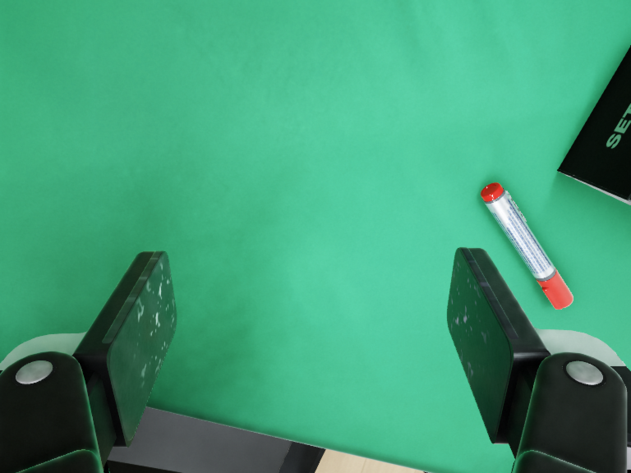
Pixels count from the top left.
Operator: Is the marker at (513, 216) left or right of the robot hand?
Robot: right
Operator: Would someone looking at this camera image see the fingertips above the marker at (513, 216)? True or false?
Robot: false
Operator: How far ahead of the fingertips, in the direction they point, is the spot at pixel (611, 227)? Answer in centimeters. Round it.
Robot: about 26 centimeters
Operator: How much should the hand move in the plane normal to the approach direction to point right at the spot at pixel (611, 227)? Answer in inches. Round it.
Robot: 10 inches to the right / 5 inches down
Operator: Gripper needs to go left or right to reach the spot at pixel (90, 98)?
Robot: left
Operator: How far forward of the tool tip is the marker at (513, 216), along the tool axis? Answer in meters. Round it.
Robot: about 0.24 meters
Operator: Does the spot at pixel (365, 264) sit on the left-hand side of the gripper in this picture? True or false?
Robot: false
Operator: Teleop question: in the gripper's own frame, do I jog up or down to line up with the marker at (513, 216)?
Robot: down
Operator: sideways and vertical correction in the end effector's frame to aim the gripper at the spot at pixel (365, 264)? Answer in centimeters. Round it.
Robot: 4 centimeters to the right / 13 centimeters down
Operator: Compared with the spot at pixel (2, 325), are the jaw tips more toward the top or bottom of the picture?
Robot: top
